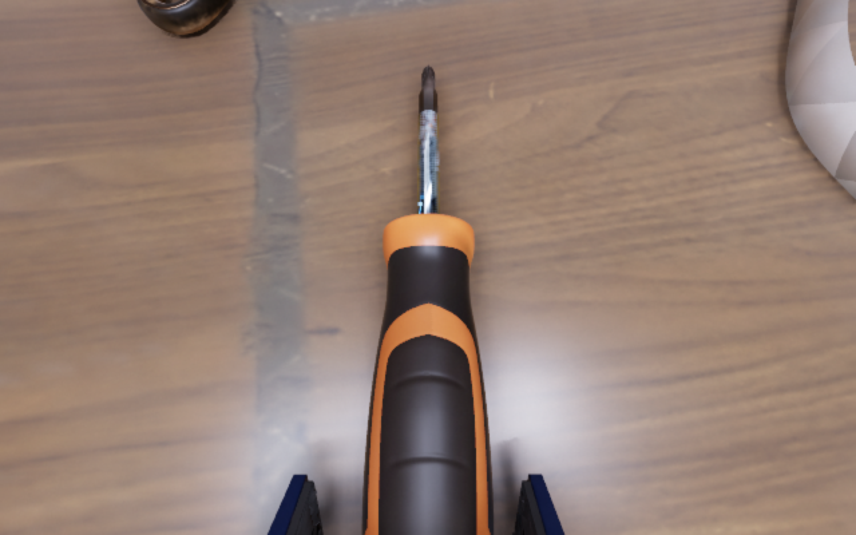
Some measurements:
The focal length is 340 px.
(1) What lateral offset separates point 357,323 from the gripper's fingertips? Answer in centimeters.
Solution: Left: 2.4 centimeters
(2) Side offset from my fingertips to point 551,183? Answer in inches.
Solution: Right: 2.2 inches
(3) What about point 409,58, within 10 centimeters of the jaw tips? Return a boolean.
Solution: False
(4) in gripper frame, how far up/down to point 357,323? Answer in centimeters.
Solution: Up: 3.4 centimeters
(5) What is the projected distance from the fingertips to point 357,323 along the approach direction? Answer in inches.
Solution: Approx. 1.8 inches
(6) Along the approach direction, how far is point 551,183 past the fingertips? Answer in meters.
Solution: Approx. 0.082 meters
